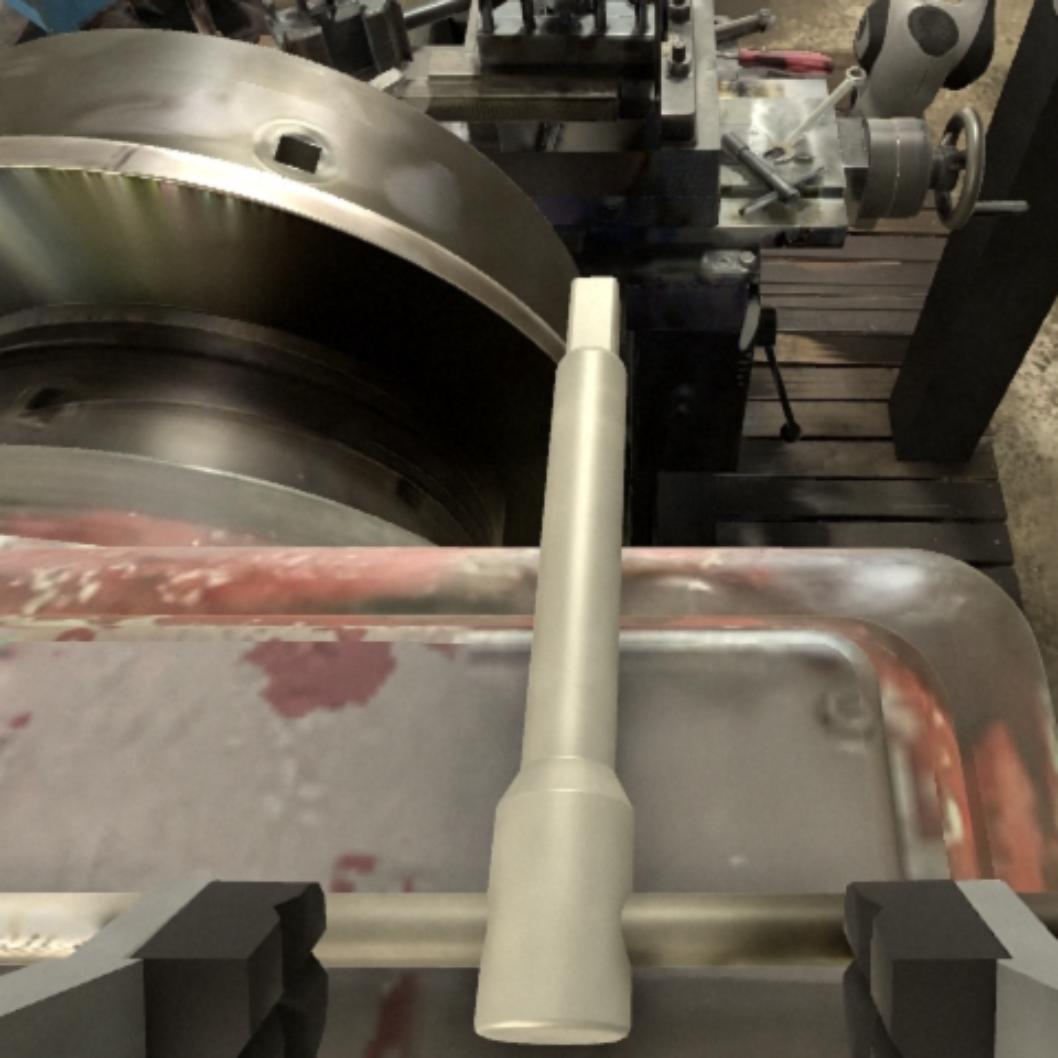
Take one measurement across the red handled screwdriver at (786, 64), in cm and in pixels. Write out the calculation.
Physical size ≈ 10.6 cm
Opposite edges: (738, 62), (834, 66)
Size in pixels = √((834 - 738)² + (66 - 62)²) = 96 px
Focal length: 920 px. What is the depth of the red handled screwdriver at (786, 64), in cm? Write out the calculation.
Depth = focal length · physical size / size in pixels = 920 · 10.6 / 96 = 101.6 cm
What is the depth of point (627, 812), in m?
0.16
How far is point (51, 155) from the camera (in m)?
0.32
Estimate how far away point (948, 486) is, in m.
1.75
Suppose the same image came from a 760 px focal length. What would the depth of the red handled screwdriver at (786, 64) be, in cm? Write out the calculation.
Depth = focal length · physical size / size in pixels = 760 · 10.6 / 96 = 83.9 cm
